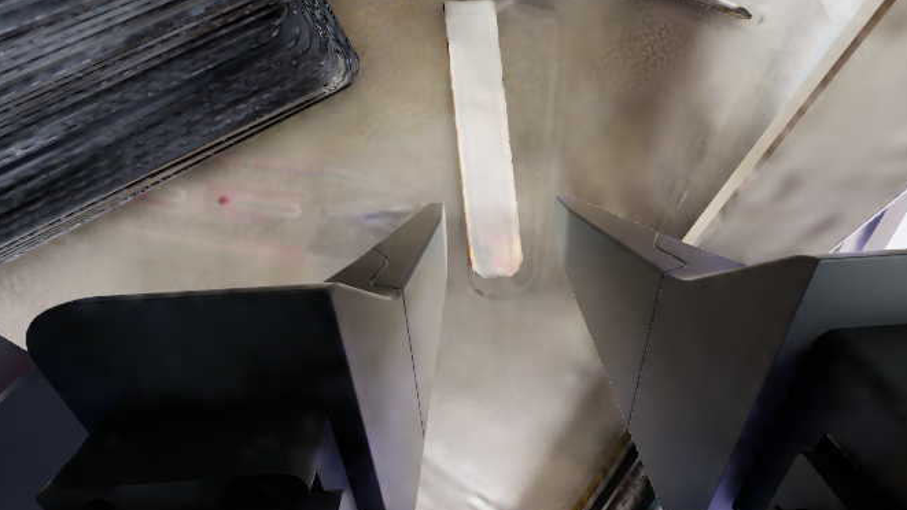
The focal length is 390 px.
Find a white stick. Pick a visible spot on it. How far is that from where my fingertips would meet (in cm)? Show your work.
Where the fingertips would meet: at (500, 217), depth: about 11.2 cm
White stick: at (485, 67), depth: about 13.5 cm
Ahead = object depth - fingertip depth = 13.5 - 11.2 = 2.3 cm
Right of the fingertips: about -0.4 cm
Down from the fingertips: about -5.1 cm
Distance = sqrt(ahead^2 + right^2 + down^2) = sqrt(2.3^2 + (-0.4)^2 + (-5.1)^2) = 5.6 cm
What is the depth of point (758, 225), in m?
0.09
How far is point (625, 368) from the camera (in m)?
0.08
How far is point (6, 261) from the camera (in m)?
0.12
